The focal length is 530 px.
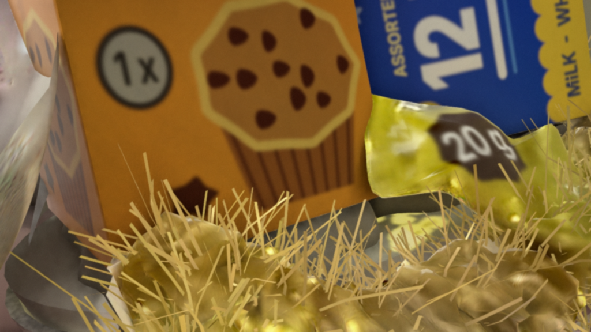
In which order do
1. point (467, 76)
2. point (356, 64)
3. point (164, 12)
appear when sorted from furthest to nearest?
point (467, 76) > point (356, 64) > point (164, 12)

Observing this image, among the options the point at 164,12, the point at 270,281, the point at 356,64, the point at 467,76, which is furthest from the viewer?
the point at 467,76

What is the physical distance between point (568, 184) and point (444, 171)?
0.128 ft

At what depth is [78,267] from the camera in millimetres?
165

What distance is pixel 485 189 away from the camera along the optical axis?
14.4 cm

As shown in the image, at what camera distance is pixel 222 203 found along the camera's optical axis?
0.133m

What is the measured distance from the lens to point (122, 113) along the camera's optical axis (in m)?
0.119

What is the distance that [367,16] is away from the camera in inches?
6.94

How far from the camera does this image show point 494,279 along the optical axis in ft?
0.405

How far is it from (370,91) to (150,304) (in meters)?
0.092

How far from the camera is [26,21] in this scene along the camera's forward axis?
0.140 m

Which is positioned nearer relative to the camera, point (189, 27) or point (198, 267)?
point (198, 267)

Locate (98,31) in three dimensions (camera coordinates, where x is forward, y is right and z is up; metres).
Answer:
(0.115, -0.043, 0.029)

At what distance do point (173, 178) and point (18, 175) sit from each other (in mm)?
45

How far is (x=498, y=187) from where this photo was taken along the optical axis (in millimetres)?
144

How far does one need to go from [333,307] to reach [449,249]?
0.041 metres

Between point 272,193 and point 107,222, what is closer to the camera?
point 107,222

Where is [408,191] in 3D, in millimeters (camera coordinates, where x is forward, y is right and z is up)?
(148, 32, -7)

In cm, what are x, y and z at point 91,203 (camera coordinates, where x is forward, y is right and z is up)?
(12.4, -4.7, -0.9)

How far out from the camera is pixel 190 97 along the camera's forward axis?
128 mm

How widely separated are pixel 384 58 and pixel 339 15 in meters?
0.029

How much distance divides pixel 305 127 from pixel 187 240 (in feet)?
0.166
